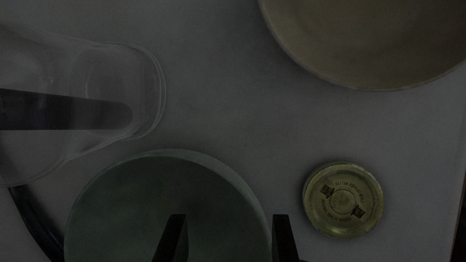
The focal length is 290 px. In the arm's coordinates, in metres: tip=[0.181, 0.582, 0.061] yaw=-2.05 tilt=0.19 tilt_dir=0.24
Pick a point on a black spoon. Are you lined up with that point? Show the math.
Black spoon: pixel (24, 208)
Going straight down, the gripper lands at: (254, 154)
Gap right in the image: about -0.218 m
Gap up in the image: about -0.056 m
Image right, in the arm's axes = (cos(yaw), sin(yaw)) = (cos(-2.05), sin(-2.05)) = (-0.461, -0.887)
Image up, in the arm's axes = (-sin(yaw), cos(yaw)) = (0.887, -0.461)
Move = gap right * image right + gap up * image up = -0.218 * (-0.461, -0.887) + (-0.056) * (0.887, -0.461) = (0.051, 0.219) m
Goal = tip + move = (0.181, 0.582) + (0.051, 0.219) = (0.232, 0.801) m
Length of the move = sqrt(0.051^2 + 0.219^2) = 0.225 m
Lined up (within 0.02 m)? 0.225 >= 0.02, so no
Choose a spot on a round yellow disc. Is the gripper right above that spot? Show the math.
Round yellow disc: pixel (358, 199)
Going straight down, the gripper lands at: (254, 154)
Gap right in the image: about 0.087 m
Gap up in the image: about -0.033 m
Image right, in the arm's axes = (cos(yaw), sin(yaw)) = (cos(-2.05), sin(-2.05)) = (-0.461, -0.887)
Image up, in the arm's axes = (-sin(yaw), cos(yaw)) = (0.887, -0.461)
Move = gap right * image right + gap up * image up = 0.087 * (-0.461, -0.887) + (-0.033) * (0.887, -0.461) = (-0.069, -0.062) m
Goal = tip + move = (0.181, 0.582) + (-0.069, -0.062) = (0.112, 0.520) m
Length of the move = sqrt((-0.069)^2 + (-0.062)^2) = 0.093 m
Lined up (within 0.02 m)? 0.093 >= 0.02, so no
